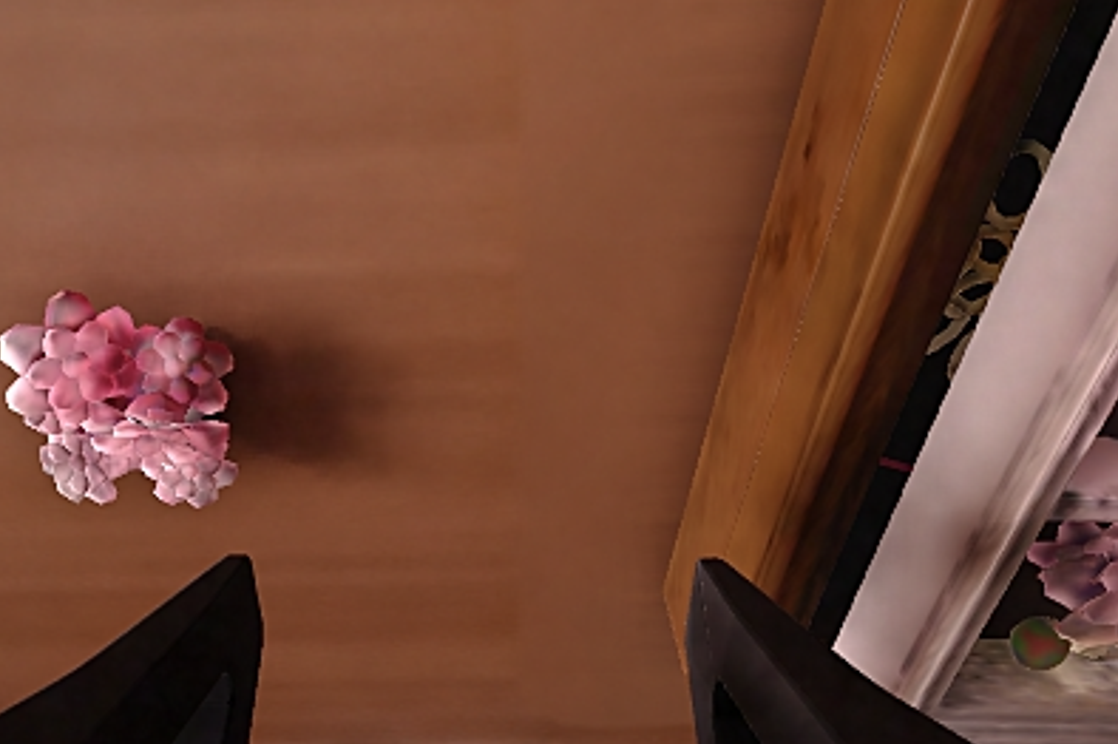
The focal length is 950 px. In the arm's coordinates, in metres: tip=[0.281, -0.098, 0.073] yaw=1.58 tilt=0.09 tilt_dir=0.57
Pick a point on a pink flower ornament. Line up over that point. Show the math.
Pink flower ornament: at (95, 384)
Going straight down, the gripper lands at: (456, 270)
Offset right in the picture ≈ -0.068 m
Offset up in the picture ≈ -0.007 m
Picture right, in the arm's axes = (cos(yaw), sin(yaw)) = (cos(1.58), sin(1.58)) = (-0.009, 1.000)
Picture up, in the arm's axes = (-sin(yaw), cos(yaw)) = (-1.000, -0.009)
Move = offset right * picture right + offset up * picture up = -0.068 * (-0.009, 1.000) + (-0.007) * (-1.000, -0.009) = (0.008, -0.068) m
Target = tip + move = (0.281, -0.098) + (0.008, -0.068) = (0.289, -0.166) m
Length of the move = sqrt(0.008^2 + (-0.068)^2) = 0.068 m
Lined up before moving (within 0.02 m)? 0.068 >= 0.02, so no
